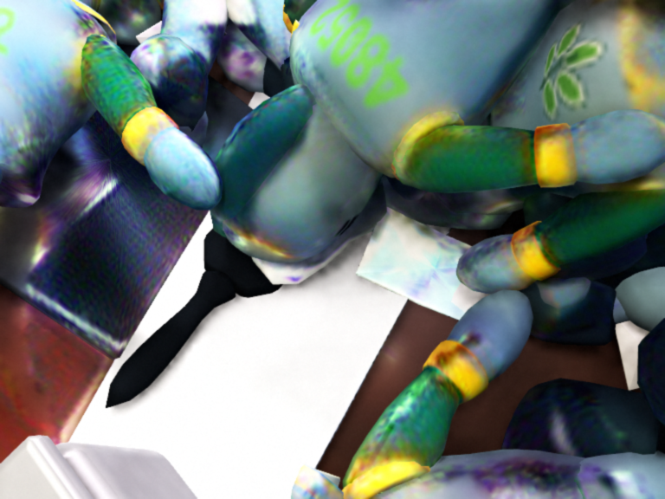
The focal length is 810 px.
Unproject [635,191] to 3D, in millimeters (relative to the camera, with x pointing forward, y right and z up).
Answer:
(299, 111, 21)

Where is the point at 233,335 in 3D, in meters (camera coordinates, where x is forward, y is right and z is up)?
(0.375, -0.046, -0.040)

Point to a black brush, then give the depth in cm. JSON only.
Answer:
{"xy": [143, 369], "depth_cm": 35.1}

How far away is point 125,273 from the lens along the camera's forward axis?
0.39m

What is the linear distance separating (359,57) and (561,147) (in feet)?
0.28

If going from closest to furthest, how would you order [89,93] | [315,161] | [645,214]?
[645,214] < [315,161] < [89,93]

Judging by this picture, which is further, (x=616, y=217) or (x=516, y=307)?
(x=516, y=307)

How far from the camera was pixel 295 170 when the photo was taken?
330 millimetres

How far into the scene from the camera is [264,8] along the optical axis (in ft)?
1.33

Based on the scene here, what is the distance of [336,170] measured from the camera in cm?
32.9

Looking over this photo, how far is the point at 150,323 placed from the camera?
0.38 m

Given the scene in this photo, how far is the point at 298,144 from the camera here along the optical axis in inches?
12.94

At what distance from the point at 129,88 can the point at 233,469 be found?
0.17m

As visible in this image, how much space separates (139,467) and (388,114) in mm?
241

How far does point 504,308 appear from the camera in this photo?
329 millimetres

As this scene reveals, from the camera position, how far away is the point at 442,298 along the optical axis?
398 millimetres

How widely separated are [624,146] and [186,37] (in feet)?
0.74

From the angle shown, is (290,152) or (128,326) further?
(128,326)
